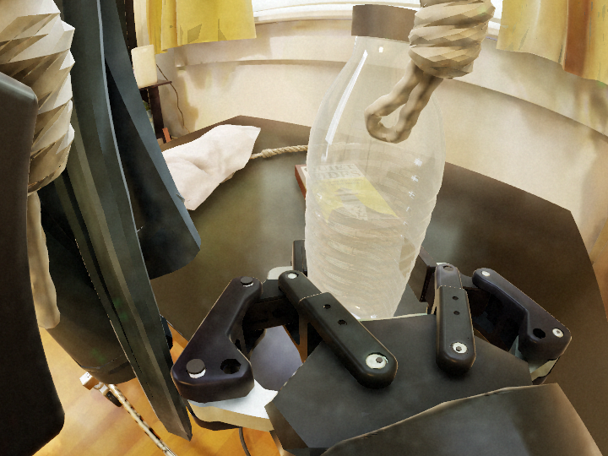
> distance the twisted rope at (264, 153) and the spot at pixel (431, 232)
(A) 0.324 meters
(B) 0.514 meters
A
> How far is the spot at pixel (67, 312) away from the spot at pixel (491, 127)?
(A) 0.262 meters
(B) 1.009 meters
(C) 0.644 meters
(D) 0.411 meters
B
> Distance from camera to the twisted rope at (264, 153) minus distance to the spot at pixel (238, 284): what is it?
(A) 0.219 meters
(B) 0.067 meters
(C) 0.398 meters
(D) 0.121 meters
C
